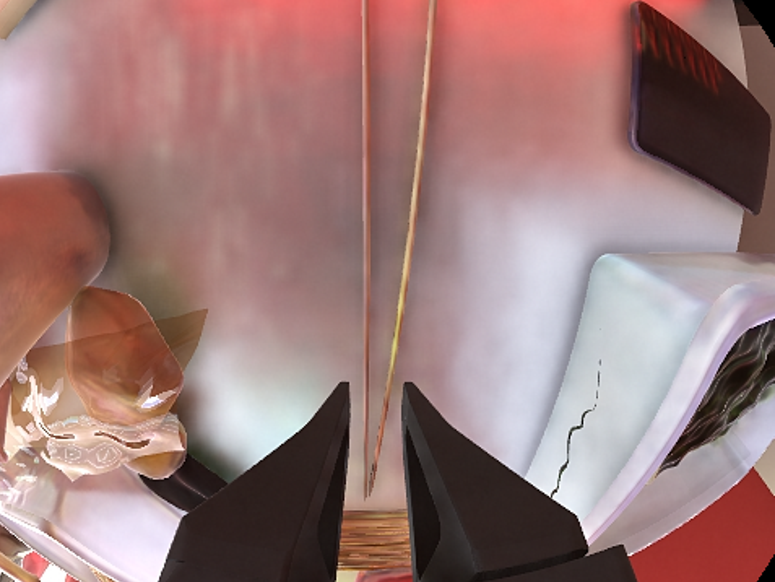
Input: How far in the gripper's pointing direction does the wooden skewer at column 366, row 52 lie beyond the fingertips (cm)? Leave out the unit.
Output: 4.0
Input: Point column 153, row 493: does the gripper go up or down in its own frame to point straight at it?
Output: down
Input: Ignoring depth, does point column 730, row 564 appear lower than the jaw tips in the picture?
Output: yes
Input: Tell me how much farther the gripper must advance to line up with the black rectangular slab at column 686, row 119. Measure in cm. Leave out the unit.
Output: 4.4
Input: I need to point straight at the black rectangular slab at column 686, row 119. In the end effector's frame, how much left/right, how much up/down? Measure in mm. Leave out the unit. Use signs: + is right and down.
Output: 158, -119
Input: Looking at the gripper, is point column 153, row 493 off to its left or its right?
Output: left
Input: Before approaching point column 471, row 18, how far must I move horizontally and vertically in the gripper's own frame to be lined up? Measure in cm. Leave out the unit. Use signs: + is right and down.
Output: 3.6, -13.4
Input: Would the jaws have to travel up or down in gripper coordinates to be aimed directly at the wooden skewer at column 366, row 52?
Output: up
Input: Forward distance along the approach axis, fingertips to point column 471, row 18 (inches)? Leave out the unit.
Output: 1.8
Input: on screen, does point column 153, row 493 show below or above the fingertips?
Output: below
